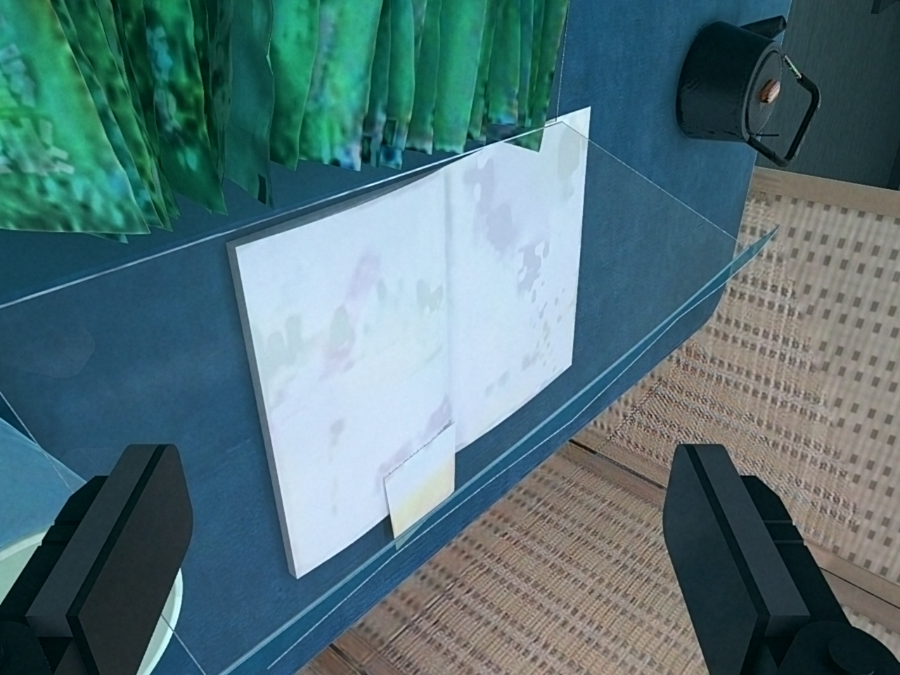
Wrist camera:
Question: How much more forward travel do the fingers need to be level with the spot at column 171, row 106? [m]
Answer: about 0.093 metres

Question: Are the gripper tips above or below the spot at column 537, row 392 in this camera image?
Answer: below

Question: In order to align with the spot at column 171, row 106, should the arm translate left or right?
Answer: left

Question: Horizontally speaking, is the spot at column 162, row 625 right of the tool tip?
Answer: no

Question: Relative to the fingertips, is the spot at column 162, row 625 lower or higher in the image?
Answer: lower

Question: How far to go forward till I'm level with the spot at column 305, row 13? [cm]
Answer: about 13.0 centimetres

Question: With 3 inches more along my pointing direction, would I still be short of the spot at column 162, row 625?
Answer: no

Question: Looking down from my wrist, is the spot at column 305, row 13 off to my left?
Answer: yes

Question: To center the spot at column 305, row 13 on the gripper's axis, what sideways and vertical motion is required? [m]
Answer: 0.038 metres to the left and 0.061 metres up

